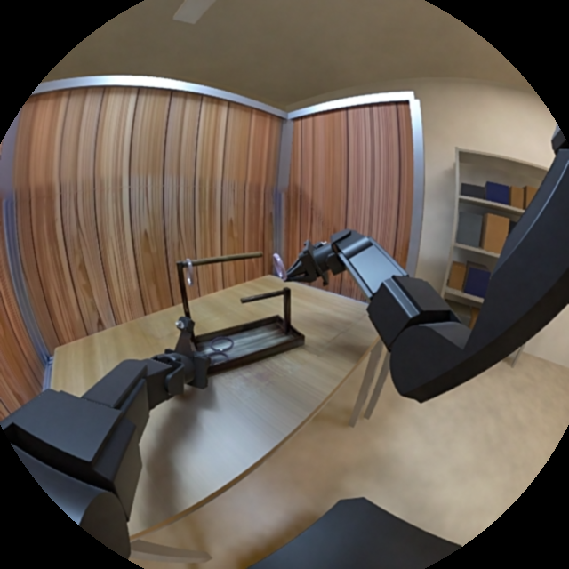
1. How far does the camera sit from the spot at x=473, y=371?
152 mm
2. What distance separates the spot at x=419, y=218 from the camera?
676 mm
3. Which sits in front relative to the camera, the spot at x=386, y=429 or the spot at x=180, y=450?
the spot at x=180, y=450
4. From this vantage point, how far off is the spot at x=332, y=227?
953 mm
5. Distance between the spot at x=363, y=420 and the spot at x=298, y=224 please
1172 mm
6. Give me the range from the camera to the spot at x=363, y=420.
1059 mm
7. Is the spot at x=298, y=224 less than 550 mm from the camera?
nope
